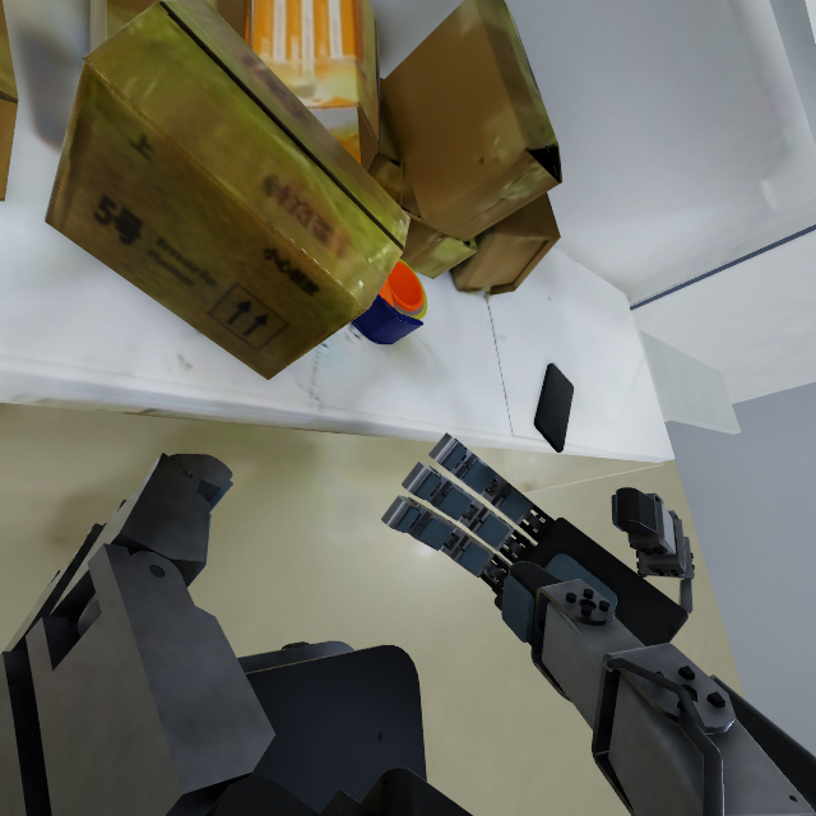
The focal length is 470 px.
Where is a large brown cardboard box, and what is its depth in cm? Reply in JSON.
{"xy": [194, 227], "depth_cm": 34.3}
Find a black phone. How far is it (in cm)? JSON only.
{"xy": [546, 422], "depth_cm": 81.3}
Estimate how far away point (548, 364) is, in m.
0.90
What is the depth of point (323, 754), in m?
0.72
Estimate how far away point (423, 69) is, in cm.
55.0
